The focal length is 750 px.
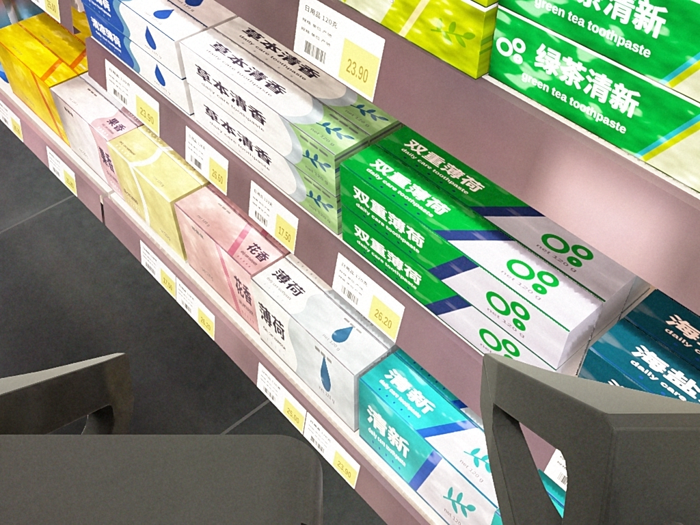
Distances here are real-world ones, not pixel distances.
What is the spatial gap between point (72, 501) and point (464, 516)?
661mm

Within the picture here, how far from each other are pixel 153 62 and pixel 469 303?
0.459 metres

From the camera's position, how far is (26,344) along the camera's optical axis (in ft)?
3.755

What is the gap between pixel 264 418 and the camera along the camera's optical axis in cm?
105.3

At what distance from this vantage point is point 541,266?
53.2cm

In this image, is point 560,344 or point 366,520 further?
point 366,520

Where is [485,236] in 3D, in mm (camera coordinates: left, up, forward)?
(-100, 19, 553)

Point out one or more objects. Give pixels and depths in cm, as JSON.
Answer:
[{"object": "toothpaste box", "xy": [665, 130], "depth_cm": 36.3}]

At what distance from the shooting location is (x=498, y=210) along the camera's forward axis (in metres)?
0.572

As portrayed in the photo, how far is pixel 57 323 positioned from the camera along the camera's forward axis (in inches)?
46.08

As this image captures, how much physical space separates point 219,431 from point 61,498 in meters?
0.984

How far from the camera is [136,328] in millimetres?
1162

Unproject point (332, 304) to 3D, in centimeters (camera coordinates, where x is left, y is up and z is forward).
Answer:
(1.8, -4.4, 79.1)

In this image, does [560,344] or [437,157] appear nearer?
[560,344]

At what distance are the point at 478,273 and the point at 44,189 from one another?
3.539 ft

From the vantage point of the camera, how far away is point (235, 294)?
2.935ft

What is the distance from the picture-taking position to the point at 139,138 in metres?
0.984
